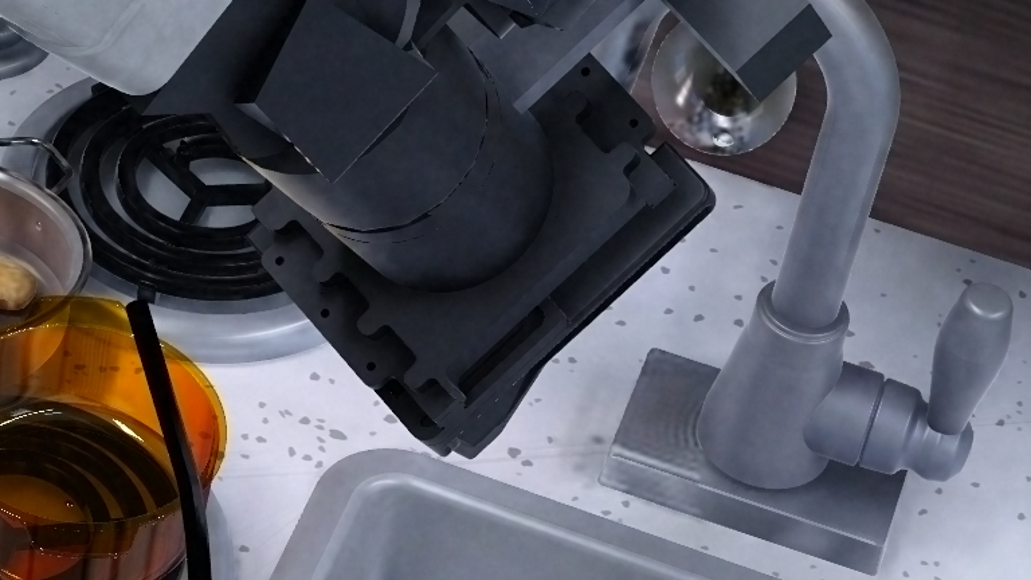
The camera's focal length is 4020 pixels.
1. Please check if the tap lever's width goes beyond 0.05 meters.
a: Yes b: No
b
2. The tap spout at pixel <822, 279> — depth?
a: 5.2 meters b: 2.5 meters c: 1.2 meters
c
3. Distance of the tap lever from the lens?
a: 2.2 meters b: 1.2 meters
b
